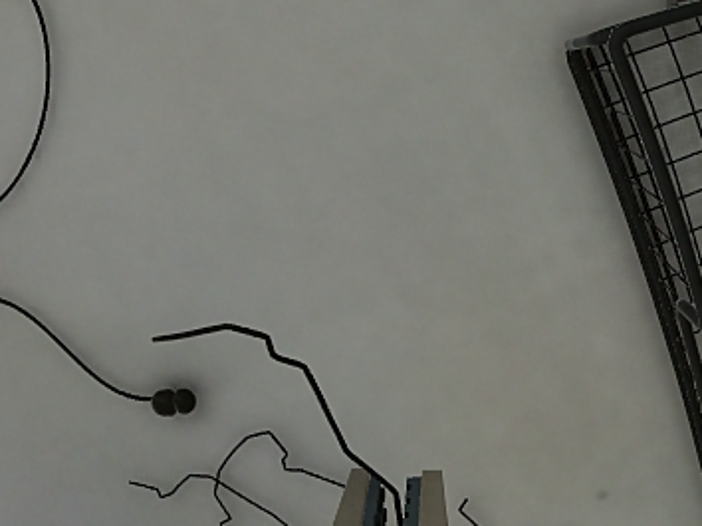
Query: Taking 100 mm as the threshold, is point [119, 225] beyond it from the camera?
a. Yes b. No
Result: a. Yes
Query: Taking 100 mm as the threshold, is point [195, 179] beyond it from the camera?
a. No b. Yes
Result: b. Yes
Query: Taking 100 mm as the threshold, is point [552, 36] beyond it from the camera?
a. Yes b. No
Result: a. Yes
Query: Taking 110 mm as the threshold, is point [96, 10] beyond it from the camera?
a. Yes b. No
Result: a. Yes
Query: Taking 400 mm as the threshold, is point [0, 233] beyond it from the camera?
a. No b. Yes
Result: a. No
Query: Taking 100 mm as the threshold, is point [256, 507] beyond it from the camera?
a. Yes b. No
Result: a. Yes
